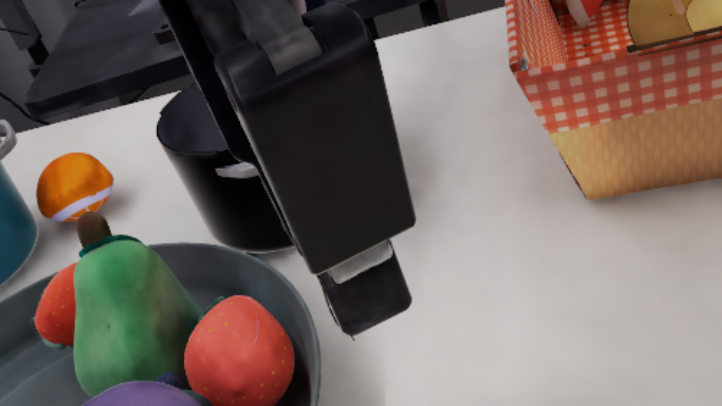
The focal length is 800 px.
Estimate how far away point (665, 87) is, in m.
0.36
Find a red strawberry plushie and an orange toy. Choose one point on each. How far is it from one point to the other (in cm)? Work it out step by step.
Red strawberry plushie: pixel (245, 385), depth ≈ 33.8 cm
Orange toy: pixel (66, 185), depth ≈ 54.8 cm
Difference across the image ≈ 16.9 cm
Depth difference = 54.8 − 33.8 = 21.0 cm
Total distance = √(difference across the image² + depth difference²) = √(16.9² + 21.0²) = 27.0 cm
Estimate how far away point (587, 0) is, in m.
0.54
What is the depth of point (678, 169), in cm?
40.5
